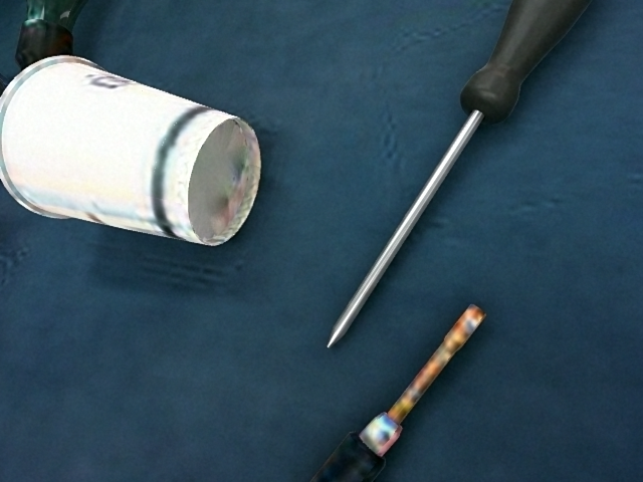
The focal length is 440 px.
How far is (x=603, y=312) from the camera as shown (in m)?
0.14

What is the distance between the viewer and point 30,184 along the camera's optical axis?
7.03 inches

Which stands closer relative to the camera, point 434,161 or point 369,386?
point 369,386

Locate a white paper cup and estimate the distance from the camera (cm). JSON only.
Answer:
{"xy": [111, 160], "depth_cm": 16.2}

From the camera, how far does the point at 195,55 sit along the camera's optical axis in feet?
0.85

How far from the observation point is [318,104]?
0.699 ft

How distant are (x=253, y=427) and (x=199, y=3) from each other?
0.820ft

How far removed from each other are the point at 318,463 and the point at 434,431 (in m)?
0.04

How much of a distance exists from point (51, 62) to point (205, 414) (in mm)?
157

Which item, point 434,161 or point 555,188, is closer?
point 555,188

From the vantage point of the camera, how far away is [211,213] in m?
0.18

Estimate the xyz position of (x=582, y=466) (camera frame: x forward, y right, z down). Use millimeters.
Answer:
(129, 76, 66)

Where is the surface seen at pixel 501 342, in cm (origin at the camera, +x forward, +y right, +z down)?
(14.8, 6.1, 3.4)

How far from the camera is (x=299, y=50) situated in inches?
9.10

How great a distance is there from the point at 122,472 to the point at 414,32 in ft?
0.76

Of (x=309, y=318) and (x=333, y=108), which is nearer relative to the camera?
(x=309, y=318)

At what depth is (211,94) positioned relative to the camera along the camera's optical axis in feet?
0.79

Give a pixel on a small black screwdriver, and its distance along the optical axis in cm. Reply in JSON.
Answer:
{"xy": [369, 449], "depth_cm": 13.7}

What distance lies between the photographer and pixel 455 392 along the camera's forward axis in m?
0.15
